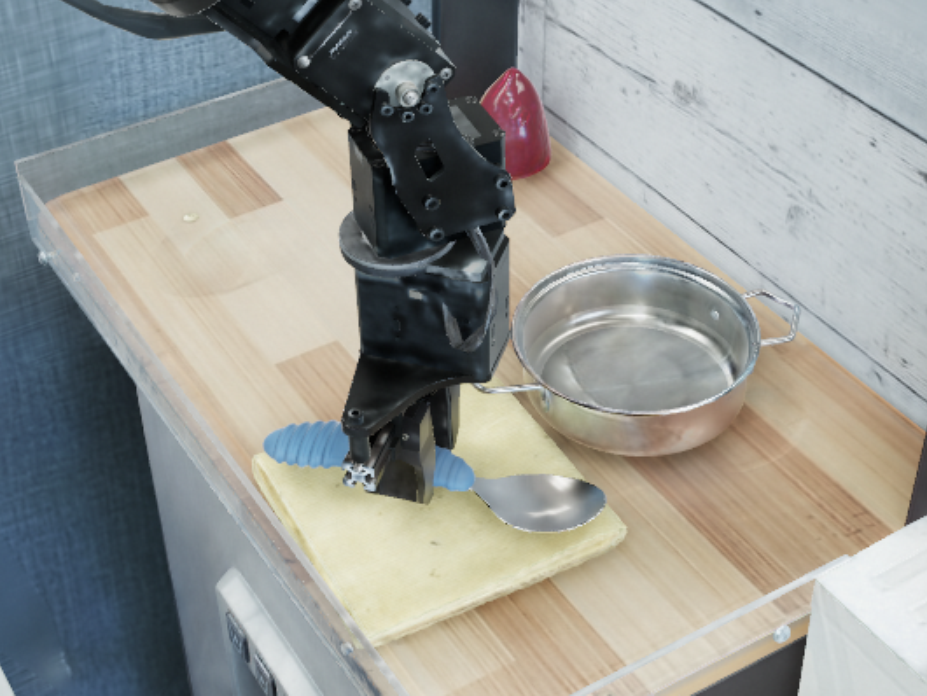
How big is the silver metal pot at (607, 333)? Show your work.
Actual span: about 9.7 cm
Edges: (528, 290), (743, 402)
Span in pixels = sqrt((743 - 528)^2 + (402 - 290)^2) = 242 px
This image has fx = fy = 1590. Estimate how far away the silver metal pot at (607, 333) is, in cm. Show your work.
Distance from the camera = focal length * actual span / span in pixels = 1590 * 9.7 / 242 = 63.7 cm
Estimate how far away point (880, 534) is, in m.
0.577
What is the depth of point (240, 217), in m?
0.757
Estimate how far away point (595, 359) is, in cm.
65.9
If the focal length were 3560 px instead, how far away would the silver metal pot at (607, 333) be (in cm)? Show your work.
Distance from the camera = focal length * actual span / span in pixels = 3560 * 9.7 / 242 = 142.7 cm
